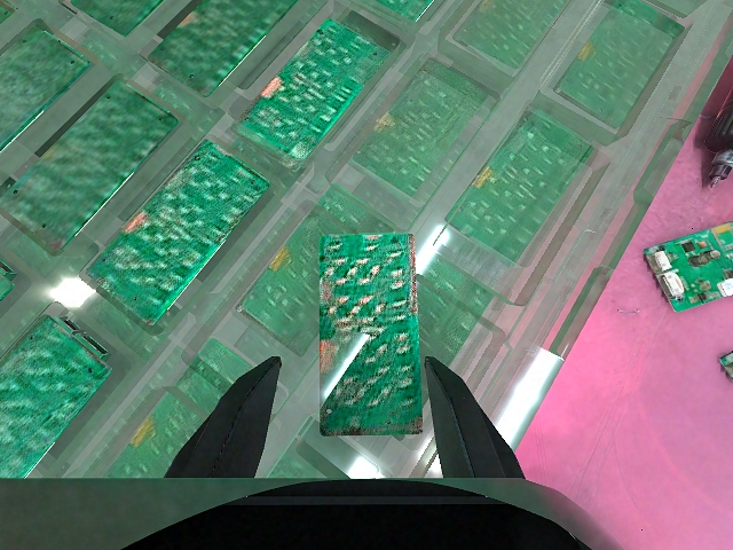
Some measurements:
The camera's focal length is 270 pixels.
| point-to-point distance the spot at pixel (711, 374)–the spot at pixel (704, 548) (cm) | 10.4 |
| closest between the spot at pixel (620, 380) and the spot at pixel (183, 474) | spot at pixel (183, 474) |
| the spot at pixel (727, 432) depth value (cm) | 17.6 |
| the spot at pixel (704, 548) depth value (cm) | 16.5 |
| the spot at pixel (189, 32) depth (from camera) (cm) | 16.6 |
